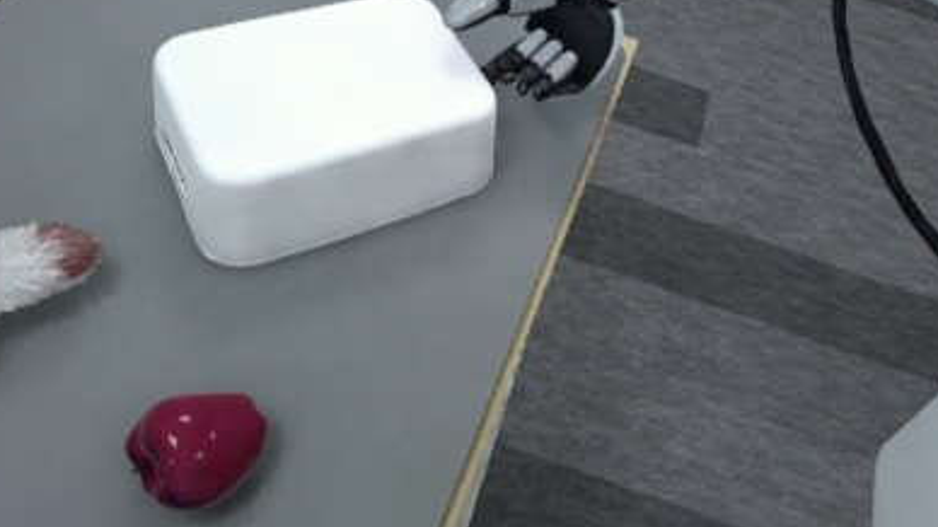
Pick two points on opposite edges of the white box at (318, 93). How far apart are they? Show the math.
True size: about 21.1 cm
Opposite edges: (294, 12), (361, 231)
Size in the image = sqrt((361 - 294)^2 + (231 - 12)^2) = 229 px
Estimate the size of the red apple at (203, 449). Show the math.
True size: about 7.7 cm
Opposite edges: (157, 403), (239, 485)
Size in the image = sqrt((239 - 157)^2 + (485 - 403)^2) = 116 px
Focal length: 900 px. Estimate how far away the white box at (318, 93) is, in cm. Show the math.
Distance = focal length * true size / size in the image = 900 * 21.1 / 229 = 82.9 cm
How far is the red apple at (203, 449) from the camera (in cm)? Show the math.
Distance = focal length * true size / size in the image = 900 * 7.7 / 116 = 59.7 cm
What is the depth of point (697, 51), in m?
2.332
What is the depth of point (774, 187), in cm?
205.8
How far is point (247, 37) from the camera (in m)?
0.795
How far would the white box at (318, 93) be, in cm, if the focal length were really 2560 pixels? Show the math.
Distance = focal length * true size / size in the image = 2560 * 21.1 / 229 = 235.9 cm
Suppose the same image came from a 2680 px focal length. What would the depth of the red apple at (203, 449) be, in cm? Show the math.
Distance = focal length * true size / size in the image = 2680 * 7.7 / 116 = 177.9 cm
